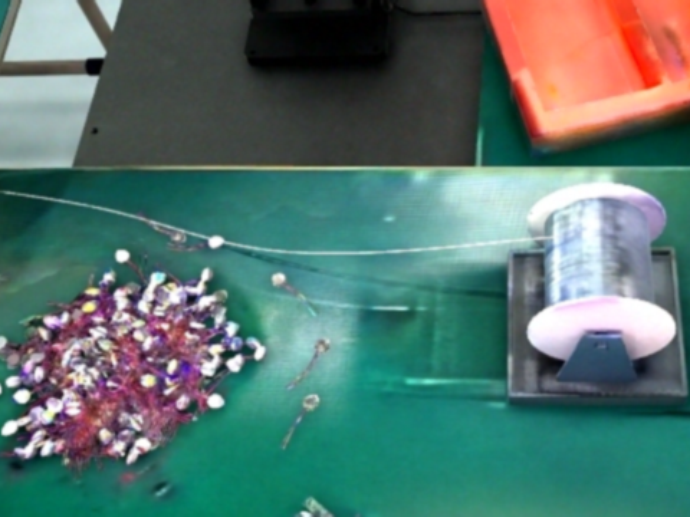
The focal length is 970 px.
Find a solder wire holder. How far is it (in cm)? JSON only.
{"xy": [610, 309], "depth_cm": 44.4}
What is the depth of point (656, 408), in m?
0.503
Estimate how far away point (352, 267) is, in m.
0.563
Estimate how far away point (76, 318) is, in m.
0.558
